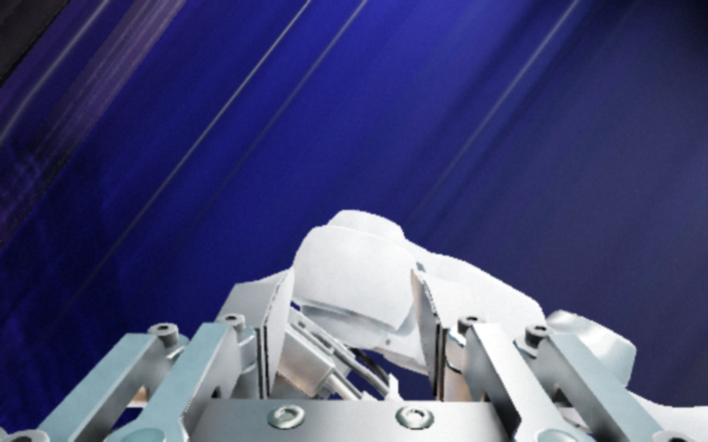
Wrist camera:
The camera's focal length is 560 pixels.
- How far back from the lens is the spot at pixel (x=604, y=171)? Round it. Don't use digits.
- one hundred thirty-four centimetres
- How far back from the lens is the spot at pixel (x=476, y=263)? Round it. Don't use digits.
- one hundred thirty-one centimetres
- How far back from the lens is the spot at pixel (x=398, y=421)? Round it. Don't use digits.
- nine centimetres
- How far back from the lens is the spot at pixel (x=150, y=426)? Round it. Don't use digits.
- seven centimetres
